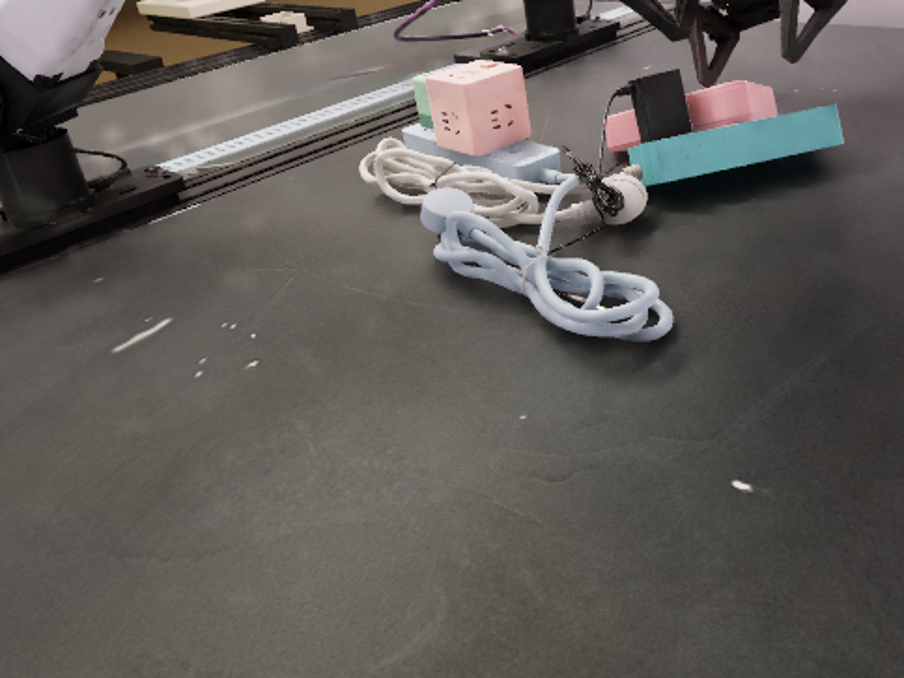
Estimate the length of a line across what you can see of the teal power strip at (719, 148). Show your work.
Actual size ≈ 16.9 cm
Endpoints: (622, 169), (840, 124)
Size in the image = sqrt((840 - 622)^2 + (169 - 124)^2) = 223 px
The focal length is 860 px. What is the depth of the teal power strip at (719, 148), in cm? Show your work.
Distance = focal length * actual size / size in the image = 860 * 16.9 / 223 = 65.2 cm
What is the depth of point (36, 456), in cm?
43.7
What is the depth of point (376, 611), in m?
0.325
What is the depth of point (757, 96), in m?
0.680
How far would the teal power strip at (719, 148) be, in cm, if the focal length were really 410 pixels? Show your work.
Distance = focal length * actual size / size in the image = 410 * 16.9 / 223 = 31.1 cm
